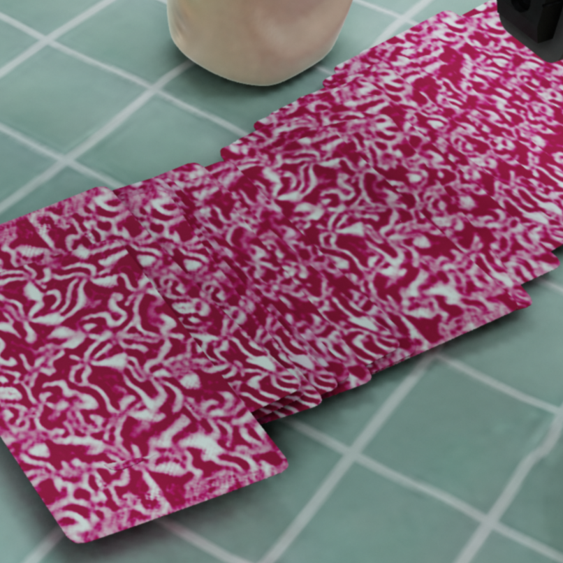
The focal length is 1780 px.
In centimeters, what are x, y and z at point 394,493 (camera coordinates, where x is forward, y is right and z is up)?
(42.6, 2.7, -5.1)

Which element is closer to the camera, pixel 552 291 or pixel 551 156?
pixel 552 291

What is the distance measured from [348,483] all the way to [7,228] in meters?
0.11

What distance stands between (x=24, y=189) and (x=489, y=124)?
0.15 m

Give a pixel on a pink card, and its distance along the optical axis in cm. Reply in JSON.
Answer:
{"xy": [93, 362], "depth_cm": 42.5}

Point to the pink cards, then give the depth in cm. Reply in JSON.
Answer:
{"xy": [527, 221], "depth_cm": 51.2}

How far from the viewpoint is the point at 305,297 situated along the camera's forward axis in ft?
1.54

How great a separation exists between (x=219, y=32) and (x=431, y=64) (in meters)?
0.08

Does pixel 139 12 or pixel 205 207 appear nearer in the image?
pixel 205 207

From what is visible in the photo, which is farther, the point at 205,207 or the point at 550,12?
the point at 205,207

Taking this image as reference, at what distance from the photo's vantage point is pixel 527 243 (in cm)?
50.3

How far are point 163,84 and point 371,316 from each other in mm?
114

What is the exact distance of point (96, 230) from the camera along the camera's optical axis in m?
0.46

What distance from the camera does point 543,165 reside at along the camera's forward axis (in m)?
0.53

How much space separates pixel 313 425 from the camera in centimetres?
43.9

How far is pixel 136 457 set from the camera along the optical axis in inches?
15.91

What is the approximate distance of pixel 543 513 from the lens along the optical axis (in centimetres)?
43.0

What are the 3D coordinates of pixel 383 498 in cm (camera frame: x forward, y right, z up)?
(42.4, 2.4, -5.2)

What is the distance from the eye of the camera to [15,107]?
20.28 inches
